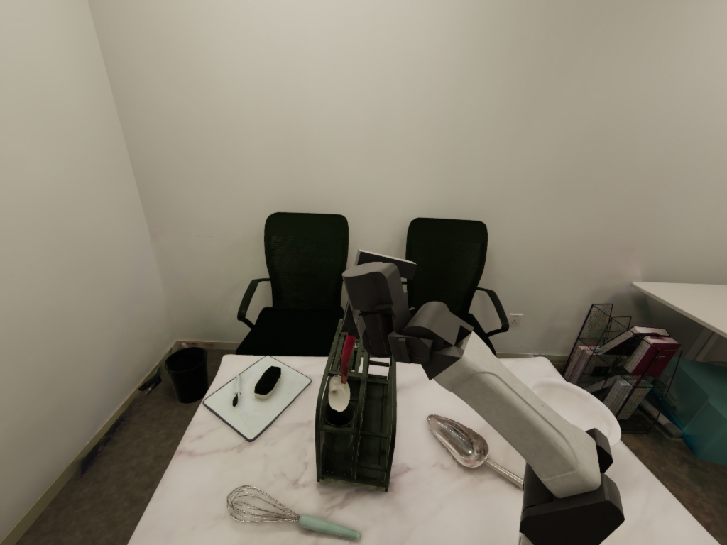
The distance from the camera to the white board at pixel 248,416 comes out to 84.3 centimeters.
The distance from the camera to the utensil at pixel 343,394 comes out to 61.6 centimeters.
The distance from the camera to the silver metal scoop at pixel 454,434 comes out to 83.3 centimeters.
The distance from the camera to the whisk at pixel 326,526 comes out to 60.6 centimeters.
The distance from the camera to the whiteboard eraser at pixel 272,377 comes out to 94.5 centimeters.
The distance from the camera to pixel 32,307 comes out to 111.7 centimeters.
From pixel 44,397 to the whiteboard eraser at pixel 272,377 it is 103.3 centimeters.
